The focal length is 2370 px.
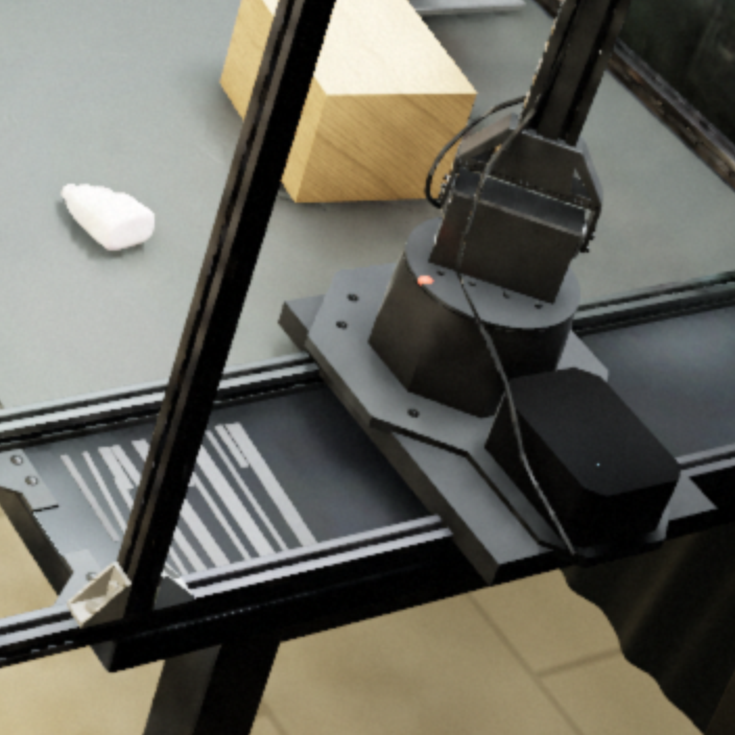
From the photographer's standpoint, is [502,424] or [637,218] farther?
[637,218]

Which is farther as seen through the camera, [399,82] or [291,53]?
[399,82]

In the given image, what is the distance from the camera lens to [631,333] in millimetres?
1781

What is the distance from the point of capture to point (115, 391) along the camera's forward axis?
153.5 cm

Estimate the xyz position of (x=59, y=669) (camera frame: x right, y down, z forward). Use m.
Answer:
(-0.311, 0.304, 2.416)

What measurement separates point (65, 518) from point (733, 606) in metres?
0.847

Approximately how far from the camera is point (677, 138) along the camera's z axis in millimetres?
2027

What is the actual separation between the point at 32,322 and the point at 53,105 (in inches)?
10.83

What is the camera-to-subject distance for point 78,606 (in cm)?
137.0

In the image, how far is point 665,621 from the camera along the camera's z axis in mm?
2201

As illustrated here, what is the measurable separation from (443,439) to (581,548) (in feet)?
0.389

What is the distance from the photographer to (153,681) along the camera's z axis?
2436 mm

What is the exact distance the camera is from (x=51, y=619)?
1368 mm

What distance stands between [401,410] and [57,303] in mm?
253

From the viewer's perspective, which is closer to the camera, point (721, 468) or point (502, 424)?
point (502, 424)

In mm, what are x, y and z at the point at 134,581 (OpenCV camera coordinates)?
(-133, 122, 1363)

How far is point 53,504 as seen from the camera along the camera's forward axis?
1465 millimetres

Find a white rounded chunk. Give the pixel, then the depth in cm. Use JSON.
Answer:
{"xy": [126, 222], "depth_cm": 167.2}
